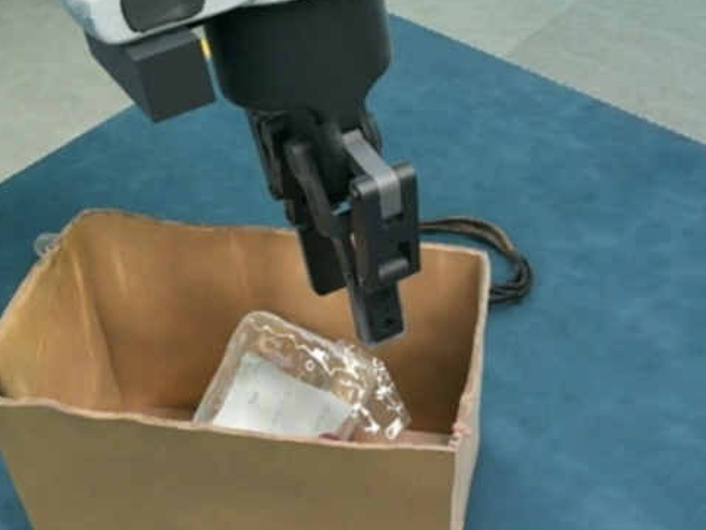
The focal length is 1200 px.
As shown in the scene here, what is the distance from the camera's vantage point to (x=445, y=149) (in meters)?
0.95

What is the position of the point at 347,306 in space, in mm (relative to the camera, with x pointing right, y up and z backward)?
(-3, -23, -665)

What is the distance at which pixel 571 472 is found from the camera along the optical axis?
71.1 cm

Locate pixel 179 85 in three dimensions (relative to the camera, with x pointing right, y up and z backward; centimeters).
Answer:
(-6.3, 6.5, -43.6)

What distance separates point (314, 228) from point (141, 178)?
1.318 feet

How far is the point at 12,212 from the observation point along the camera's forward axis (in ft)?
3.02

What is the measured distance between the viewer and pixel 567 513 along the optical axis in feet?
2.26

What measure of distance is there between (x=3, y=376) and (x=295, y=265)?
16.4cm

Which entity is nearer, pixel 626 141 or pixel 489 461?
pixel 489 461

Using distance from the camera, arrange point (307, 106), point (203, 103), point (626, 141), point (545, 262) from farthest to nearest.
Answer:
point (626, 141) > point (545, 262) > point (307, 106) > point (203, 103)

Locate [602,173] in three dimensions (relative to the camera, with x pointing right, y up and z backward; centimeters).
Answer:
(18.9, 6.9, -91.8)

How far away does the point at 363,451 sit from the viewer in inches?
21.17

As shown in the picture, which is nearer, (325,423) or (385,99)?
(325,423)

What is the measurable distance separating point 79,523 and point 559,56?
192.8cm

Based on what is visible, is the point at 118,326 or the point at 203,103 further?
the point at 118,326

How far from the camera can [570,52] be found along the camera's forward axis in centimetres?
240.9

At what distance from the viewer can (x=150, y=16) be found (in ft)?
1.42

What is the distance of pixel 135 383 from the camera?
745 millimetres

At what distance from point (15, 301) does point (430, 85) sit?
50.0cm

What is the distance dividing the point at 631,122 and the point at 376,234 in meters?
0.54

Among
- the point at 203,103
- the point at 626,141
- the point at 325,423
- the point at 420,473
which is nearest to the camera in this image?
the point at 203,103

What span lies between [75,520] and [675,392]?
372 mm

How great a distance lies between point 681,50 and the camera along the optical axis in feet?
7.85
